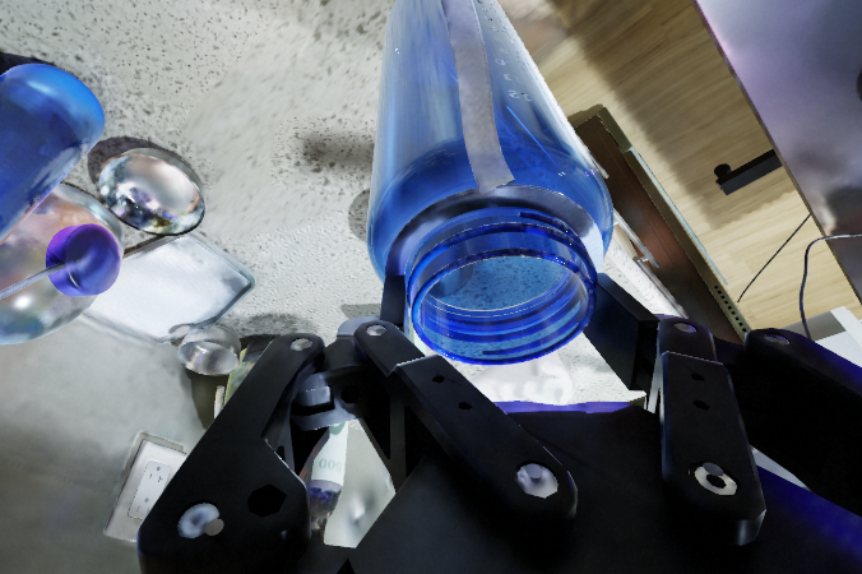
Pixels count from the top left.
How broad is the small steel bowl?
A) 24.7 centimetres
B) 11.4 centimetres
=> B)
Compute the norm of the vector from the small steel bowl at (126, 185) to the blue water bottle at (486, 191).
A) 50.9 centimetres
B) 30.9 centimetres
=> A)
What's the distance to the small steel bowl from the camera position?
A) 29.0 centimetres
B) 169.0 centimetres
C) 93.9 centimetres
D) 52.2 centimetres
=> D)
